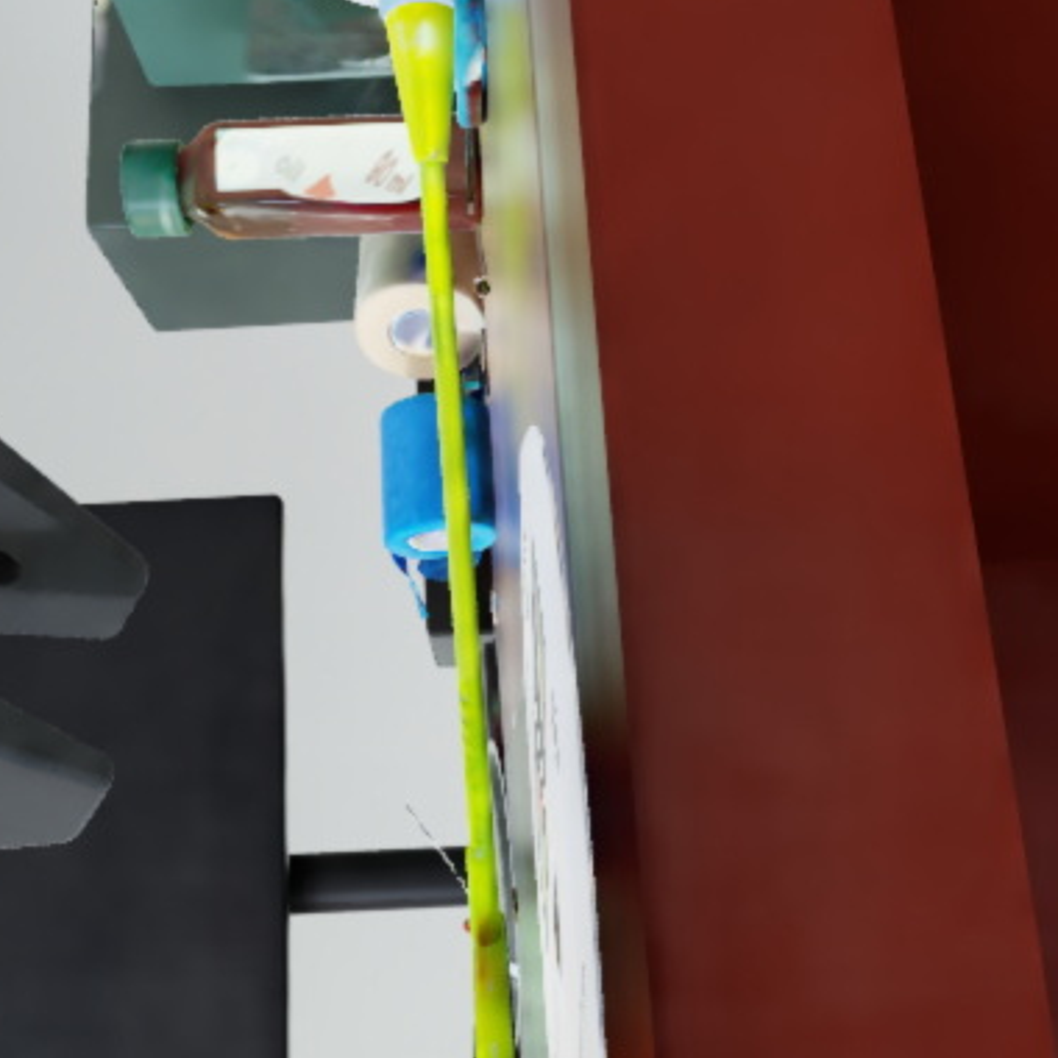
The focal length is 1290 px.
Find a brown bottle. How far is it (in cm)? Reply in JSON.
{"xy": [371, 168], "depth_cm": 46.7}
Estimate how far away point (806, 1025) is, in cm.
13.0
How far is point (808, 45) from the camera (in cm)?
16.0
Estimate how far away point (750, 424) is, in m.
0.147
